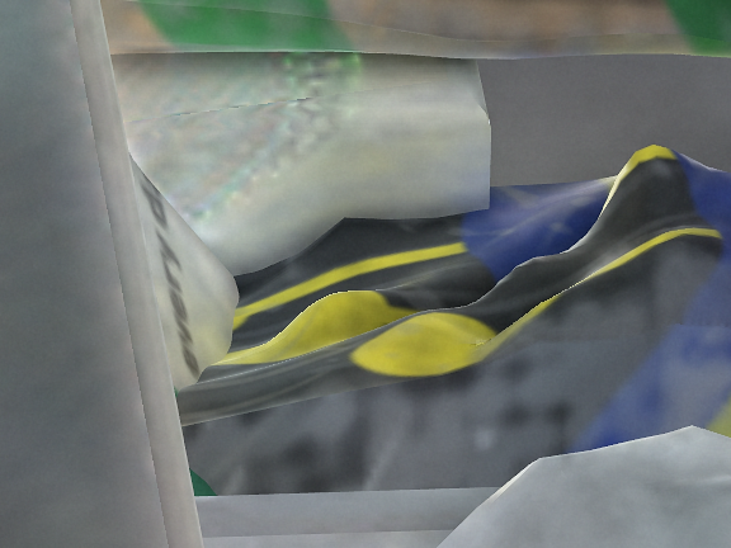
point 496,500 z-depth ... 13.2 inches
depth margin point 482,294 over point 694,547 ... 9.4 inches
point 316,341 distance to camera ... 21.6 inches
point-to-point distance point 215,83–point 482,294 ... 2.1 inches
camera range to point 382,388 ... 20.5 inches
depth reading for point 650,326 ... 20.7 inches
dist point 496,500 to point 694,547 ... 0.7 inches
